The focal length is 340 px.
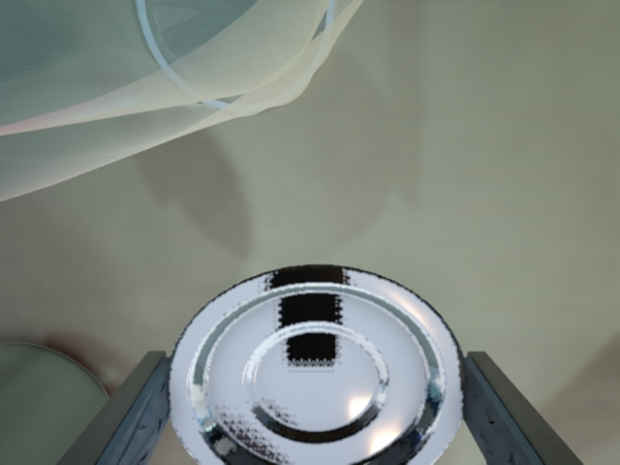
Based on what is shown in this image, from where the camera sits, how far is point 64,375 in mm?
131

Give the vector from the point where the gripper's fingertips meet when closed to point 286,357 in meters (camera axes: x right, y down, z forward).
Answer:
(-0.008, -0.006, -0.002)

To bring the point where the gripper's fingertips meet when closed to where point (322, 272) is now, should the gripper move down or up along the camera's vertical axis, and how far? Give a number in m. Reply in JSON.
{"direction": "up", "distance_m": 0.030}

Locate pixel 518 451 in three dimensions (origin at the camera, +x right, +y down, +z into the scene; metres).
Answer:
(0.039, 0.041, 0.063)

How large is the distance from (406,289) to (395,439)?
4.9 cm

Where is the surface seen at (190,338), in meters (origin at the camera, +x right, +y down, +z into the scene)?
(-0.028, 0.024, 0.078)

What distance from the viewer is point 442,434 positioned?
0.287 ft

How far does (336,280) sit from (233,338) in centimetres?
3.1

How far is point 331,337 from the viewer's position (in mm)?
86

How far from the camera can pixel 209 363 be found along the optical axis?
86mm

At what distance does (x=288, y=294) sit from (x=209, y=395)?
36 millimetres

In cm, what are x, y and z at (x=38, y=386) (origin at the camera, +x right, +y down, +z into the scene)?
(-9.8, 5.5, 12.3)

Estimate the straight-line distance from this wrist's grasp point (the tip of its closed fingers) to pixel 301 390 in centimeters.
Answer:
0.5

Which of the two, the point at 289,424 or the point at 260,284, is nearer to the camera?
the point at 260,284

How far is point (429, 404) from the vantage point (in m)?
0.088

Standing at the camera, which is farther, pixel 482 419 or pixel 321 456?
pixel 321 456

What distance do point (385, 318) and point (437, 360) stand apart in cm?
1.6

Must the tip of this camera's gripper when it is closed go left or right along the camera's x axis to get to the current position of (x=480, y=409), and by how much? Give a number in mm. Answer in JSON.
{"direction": "right", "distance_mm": 37}

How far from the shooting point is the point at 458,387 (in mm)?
83

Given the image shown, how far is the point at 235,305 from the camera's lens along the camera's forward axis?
76 millimetres

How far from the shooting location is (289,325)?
0.272 feet

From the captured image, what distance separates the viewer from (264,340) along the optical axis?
0.084 m

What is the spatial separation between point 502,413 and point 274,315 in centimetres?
5.2
